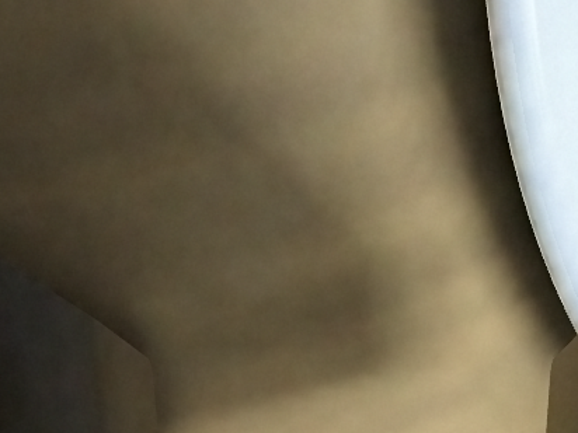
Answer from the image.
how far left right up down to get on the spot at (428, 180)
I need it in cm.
right 0.7 centimeters; up 1.3 centimeters
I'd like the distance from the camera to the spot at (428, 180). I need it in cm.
about 10.3 centimeters
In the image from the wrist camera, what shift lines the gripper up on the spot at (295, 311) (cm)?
left 0.6 centimeters; up 0.3 centimeters
